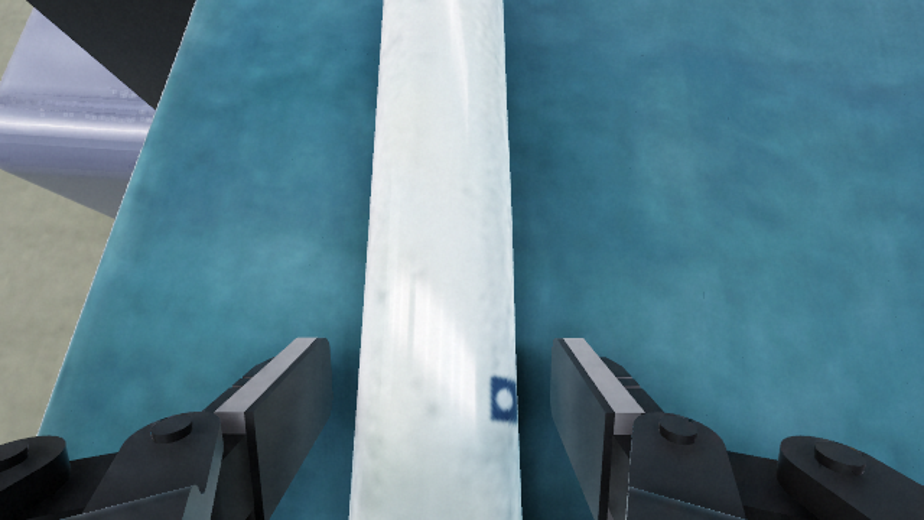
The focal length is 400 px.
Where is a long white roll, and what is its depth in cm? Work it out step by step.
Location: (430, 103)
Edges: (366, 260), (512, 260)
Apparent size = 512 − 366 = 146 px
Physical size ≈ 3.6 cm
Distance = focal length × physical size ÷ apparent size = 400 × 3.6 ÷ 146 = 9.9 cm
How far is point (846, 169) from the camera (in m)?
0.14
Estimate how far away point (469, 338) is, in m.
0.09
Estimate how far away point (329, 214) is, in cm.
13.3
